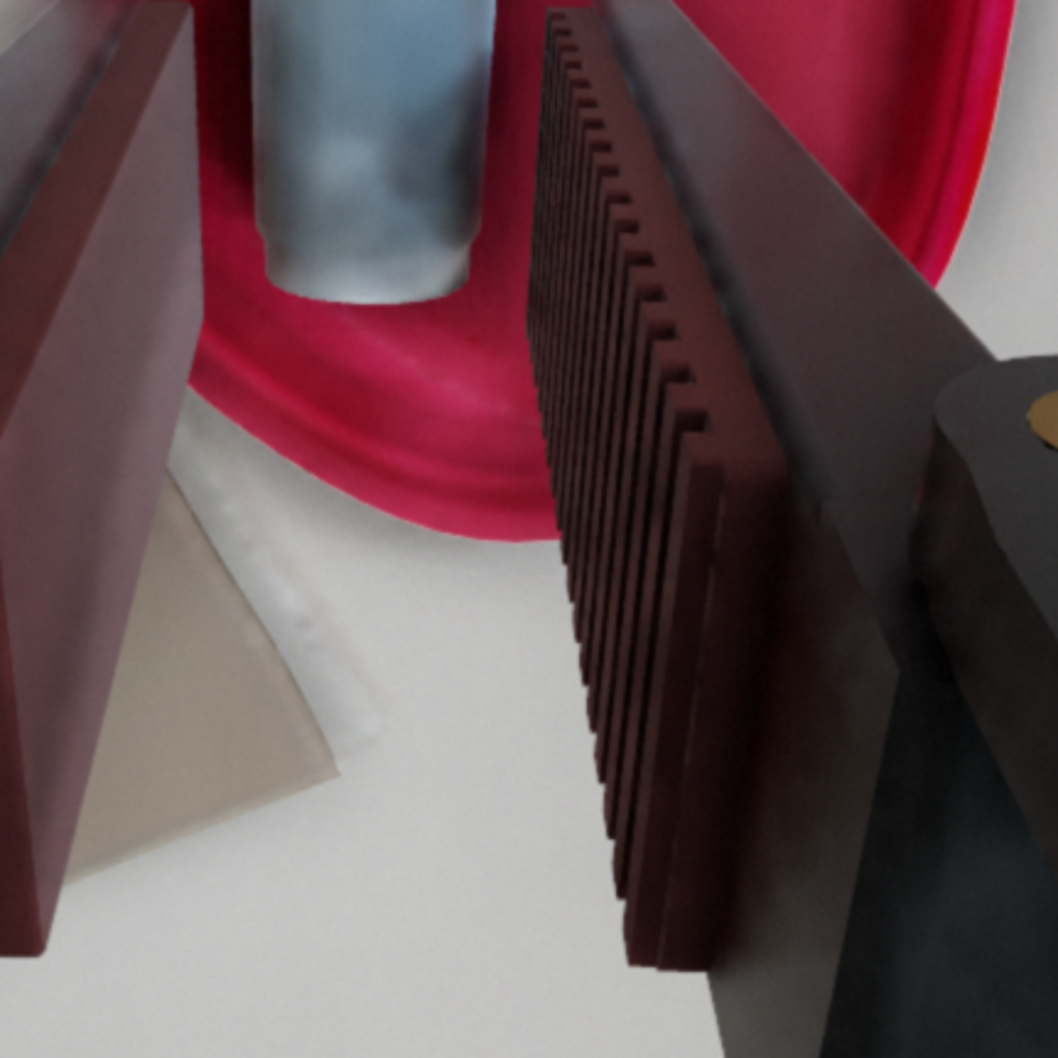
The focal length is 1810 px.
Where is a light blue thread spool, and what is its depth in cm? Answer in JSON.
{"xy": [376, 227], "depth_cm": 11.8}
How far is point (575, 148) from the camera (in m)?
0.10
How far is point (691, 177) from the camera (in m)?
0.08
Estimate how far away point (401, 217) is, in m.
0.12
